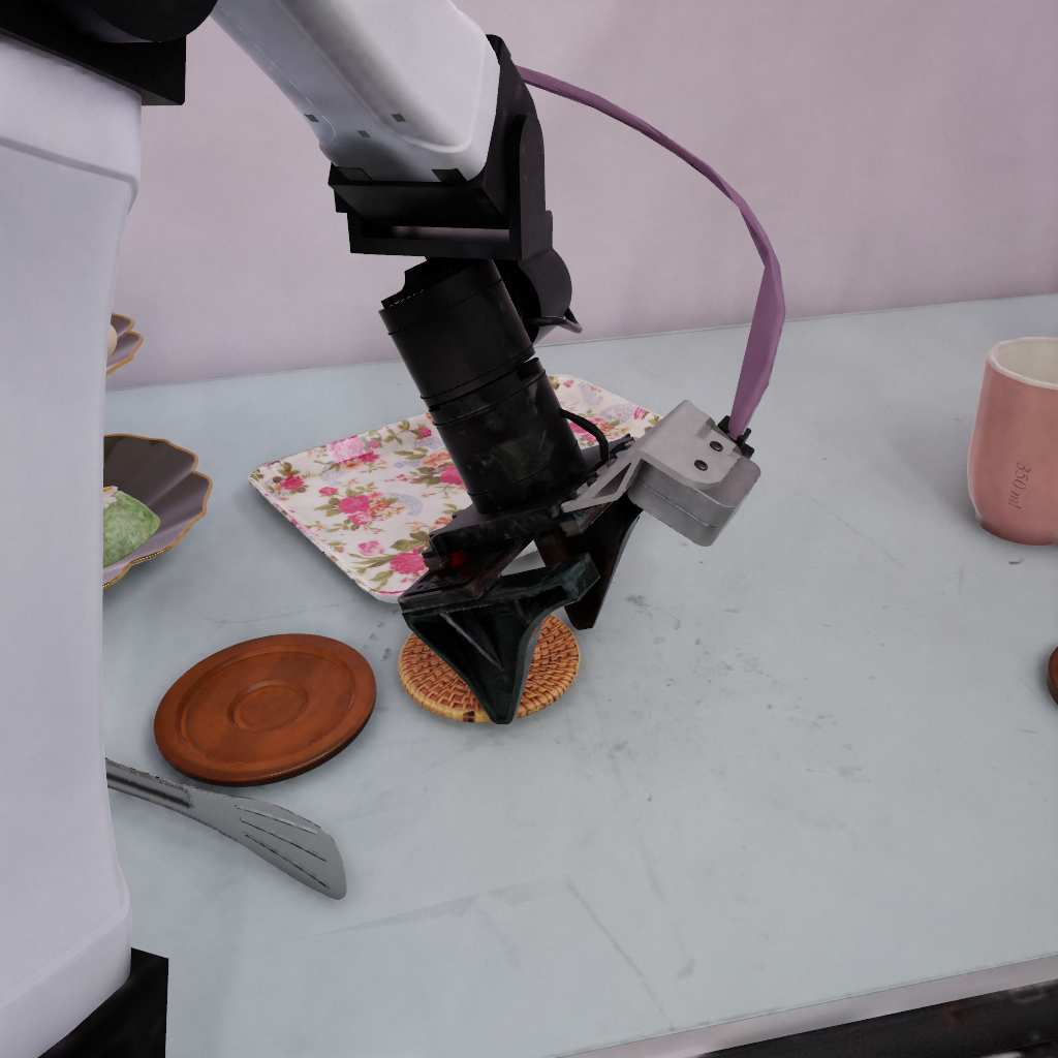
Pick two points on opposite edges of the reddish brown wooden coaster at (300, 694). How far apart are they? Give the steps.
True size ~ 11.3 cm
Edge pixels: (156, 744), (374, 676)
Size in pixels = sqrt((374 - 156)**2 + (744 - 676)**2) = 228 px
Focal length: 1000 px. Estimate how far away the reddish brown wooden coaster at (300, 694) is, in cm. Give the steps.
Distance = focal length * true size / size in pixels = 1000 * 11.3 / 228 = 49.6 cm
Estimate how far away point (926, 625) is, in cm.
57.1
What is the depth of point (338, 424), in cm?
83.9
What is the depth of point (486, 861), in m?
0.44
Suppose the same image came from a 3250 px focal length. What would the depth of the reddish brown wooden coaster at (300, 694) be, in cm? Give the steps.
Distance = focal length * true size / size in pixels = 3250 * 11.3 / 228 = 161.1 cm
